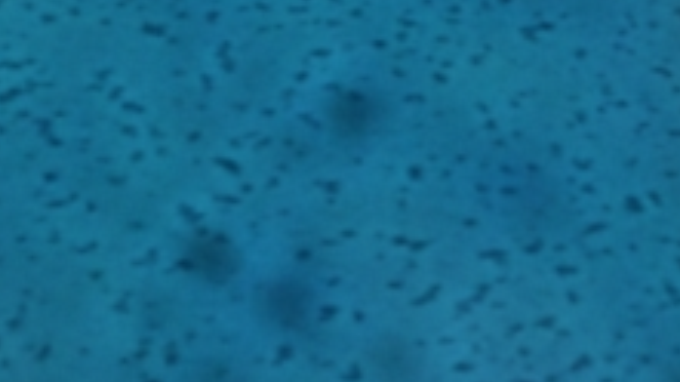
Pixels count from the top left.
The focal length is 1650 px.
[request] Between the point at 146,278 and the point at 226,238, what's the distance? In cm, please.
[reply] That's roughly 0.5 cm.
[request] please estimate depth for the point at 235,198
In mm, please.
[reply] I'd say 98 mm.
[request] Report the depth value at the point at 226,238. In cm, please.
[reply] Somewhere near 9.6 cm.
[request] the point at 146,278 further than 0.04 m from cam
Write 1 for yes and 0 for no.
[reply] 1
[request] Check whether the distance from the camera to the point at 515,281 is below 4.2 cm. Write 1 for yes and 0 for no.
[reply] 0
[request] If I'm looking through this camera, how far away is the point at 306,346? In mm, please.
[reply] Maybe 92 mm.
